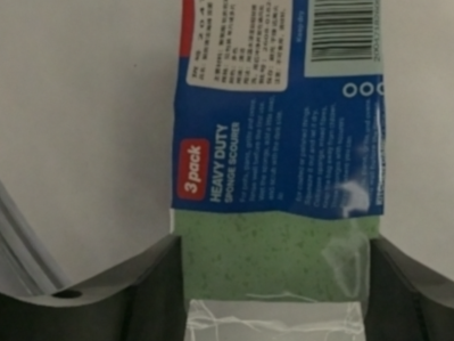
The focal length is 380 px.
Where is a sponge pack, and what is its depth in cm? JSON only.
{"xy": [300, 292], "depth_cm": 12.8}
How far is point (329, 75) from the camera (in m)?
0.121
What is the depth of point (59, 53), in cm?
20.1
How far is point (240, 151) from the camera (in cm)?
12.5
